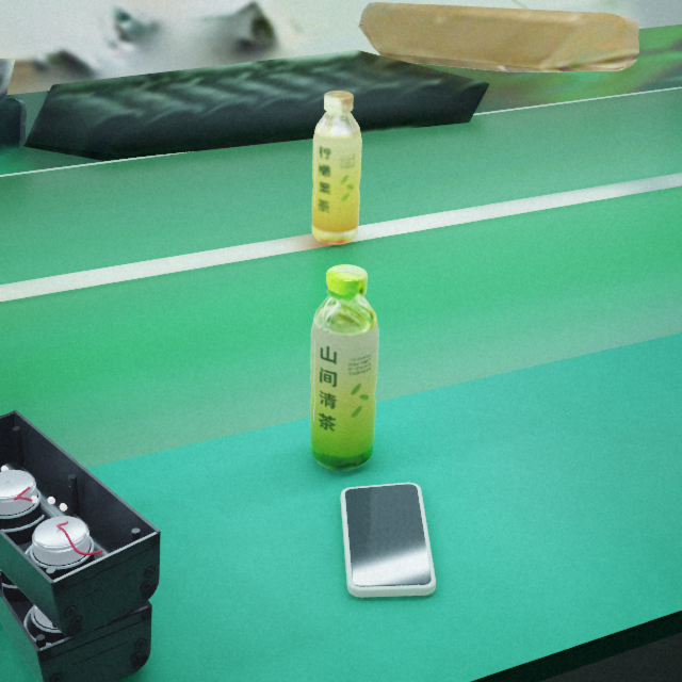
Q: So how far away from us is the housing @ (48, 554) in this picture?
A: 920 millimetres
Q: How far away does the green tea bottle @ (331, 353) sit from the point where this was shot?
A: 1127 millimetres
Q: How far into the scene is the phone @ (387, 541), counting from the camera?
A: 1084 millimetres
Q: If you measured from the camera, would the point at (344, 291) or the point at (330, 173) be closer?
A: The point at (344, 291)
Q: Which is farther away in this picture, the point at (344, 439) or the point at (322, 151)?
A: The point at (322, 151)
